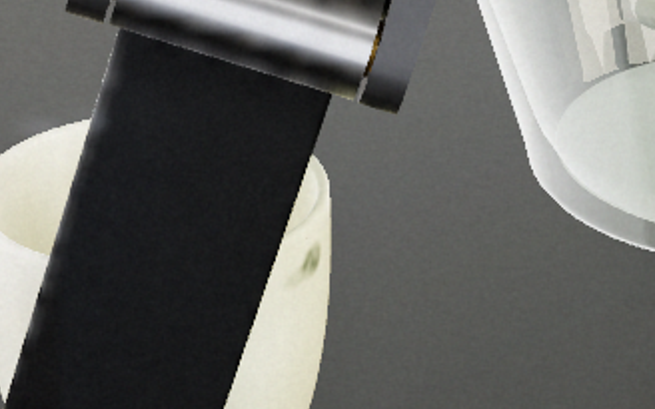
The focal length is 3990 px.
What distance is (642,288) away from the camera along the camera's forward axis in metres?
0.562

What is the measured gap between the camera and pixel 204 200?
43.3 centimetres

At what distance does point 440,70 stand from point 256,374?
0.170 meters

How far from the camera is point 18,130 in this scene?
23.97 inches

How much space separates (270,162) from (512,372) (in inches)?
4.73

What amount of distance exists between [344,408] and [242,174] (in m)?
0.109

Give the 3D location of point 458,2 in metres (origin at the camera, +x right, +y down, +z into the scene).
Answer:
(0.021, -0.033, 0.646)

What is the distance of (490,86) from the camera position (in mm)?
619

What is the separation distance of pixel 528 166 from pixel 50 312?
165 mm

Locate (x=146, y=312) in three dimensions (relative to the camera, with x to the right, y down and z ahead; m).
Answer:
(-0.020, 0.012, 0.442)

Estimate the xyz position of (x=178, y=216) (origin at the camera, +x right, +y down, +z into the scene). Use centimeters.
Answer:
(-1.6, 0.1, 43.5)

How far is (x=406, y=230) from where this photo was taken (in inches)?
22.78

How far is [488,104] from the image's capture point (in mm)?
614

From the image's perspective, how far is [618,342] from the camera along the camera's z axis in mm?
549

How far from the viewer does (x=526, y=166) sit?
595 mm

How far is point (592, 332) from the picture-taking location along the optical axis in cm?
55.2
